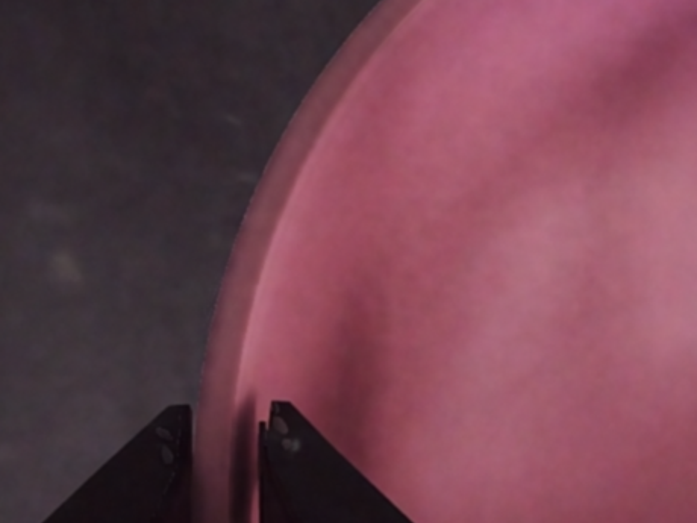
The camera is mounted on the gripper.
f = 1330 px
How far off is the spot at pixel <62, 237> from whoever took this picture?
The depth is 11.5 in.
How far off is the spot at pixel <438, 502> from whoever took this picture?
The depth is 7.2 in.
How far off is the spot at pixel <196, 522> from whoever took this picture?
The depth is 4.6 in.
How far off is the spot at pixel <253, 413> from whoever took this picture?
The depth is 5.4 in.
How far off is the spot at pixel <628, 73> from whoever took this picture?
The depth is 7.0 in.
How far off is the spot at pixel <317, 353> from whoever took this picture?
The depth is 6.3 in.
